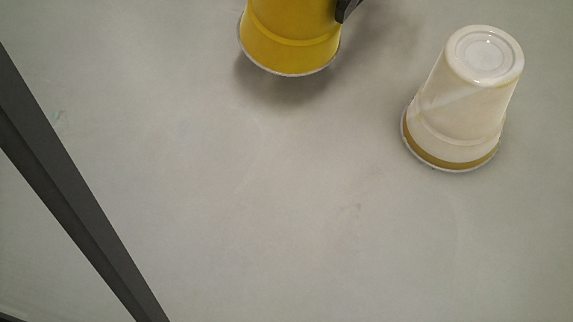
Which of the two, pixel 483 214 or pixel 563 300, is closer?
pixel 563 300

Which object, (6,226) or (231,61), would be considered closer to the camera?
(6,226)

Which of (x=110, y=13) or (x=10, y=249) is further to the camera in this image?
(x=110, y=13)

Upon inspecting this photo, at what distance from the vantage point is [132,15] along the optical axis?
47.8 cm

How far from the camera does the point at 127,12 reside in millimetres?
479

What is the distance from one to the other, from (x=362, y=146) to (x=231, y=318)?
14.9 cm

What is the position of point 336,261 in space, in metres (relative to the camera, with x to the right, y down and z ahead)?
(0.032, 0.063, 0.375)

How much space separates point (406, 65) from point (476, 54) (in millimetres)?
99

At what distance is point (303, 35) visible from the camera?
37.3 centimetres

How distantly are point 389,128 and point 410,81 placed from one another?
47 mm

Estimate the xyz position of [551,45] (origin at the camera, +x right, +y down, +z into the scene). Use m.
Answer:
(0.208, -0.091, 0.468)

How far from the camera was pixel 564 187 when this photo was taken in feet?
1.326

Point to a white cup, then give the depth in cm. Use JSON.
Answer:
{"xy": [474, 89], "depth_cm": 34.9}

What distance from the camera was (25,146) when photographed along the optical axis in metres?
0.095

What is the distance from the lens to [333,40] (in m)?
0.393

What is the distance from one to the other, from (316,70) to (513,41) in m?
0.124

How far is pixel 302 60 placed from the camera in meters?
0.389

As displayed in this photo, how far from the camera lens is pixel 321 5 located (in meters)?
0.355
